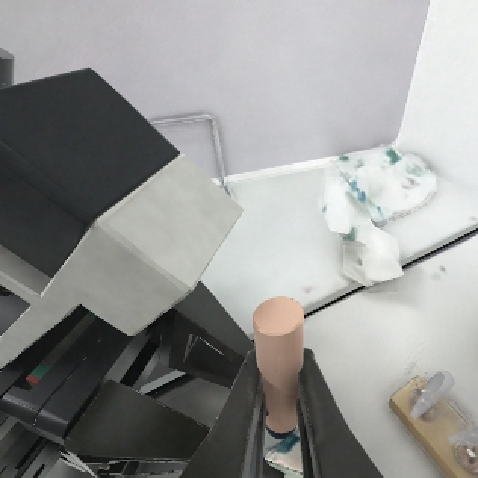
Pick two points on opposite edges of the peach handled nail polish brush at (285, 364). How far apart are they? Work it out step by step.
Actual size ≈ 1.3 cm
Edges: (257, 364), (302, 364)
Apparent size = 302 - 257 = 45 px
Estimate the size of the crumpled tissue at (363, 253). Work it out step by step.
Actual size ≈ 4.1 cm
Edges: (343, 257), (397, 247)
Apparent size = sqrt((397 - 343)^2 + (257 - 247)^2) = 55 px
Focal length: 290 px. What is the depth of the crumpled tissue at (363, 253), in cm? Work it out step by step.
Distance from the camera = focal length * actual size / apparent size = 290 * 4.1 / 55 = 21.6 cm
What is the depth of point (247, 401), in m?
0.071
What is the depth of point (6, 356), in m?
0.079
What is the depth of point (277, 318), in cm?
7.2
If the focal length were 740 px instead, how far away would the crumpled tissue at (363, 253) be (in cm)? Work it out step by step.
Distance from the camera = focal length * actual size / apparent size = 740 * 4.1 / 55 = 55.2 cm
